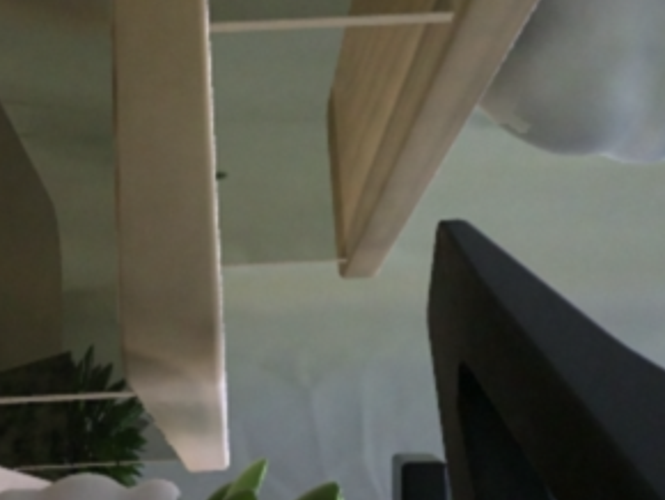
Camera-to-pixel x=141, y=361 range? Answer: 12.3 cm
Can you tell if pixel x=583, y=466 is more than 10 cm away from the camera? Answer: no
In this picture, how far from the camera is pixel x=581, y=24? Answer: 16.9 cm
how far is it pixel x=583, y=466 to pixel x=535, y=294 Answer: 2.1 cm
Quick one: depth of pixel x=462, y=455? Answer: 11.1 cm
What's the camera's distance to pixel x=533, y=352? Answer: 8.7 cm
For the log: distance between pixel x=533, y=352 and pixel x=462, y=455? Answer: 2.7 cm
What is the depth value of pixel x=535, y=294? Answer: 9.7 cm
